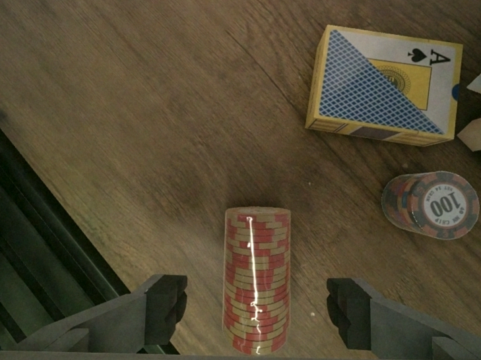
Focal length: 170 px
I can touch the surface at (236, 205) with my fingertips by moving 15 mm to the left, 35 mm up and 45 mm forward.
Measured sideways from the fingers, the position of the surface at (238, 137) is 13 mm to the left.
Measured against the claw, the surface at (109, 9) lies left.
For the fingertips to be even with the surface at (109, 9), the arm must advance 45 mm.
